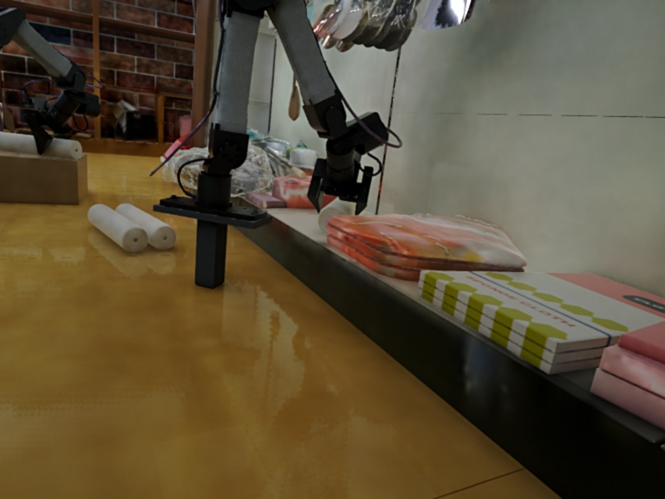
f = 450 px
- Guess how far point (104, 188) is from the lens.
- roughly 180.7cm
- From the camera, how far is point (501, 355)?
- roughly 49.8cm
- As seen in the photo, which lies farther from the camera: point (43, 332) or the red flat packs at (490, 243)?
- the red flat packs at (490, 243)
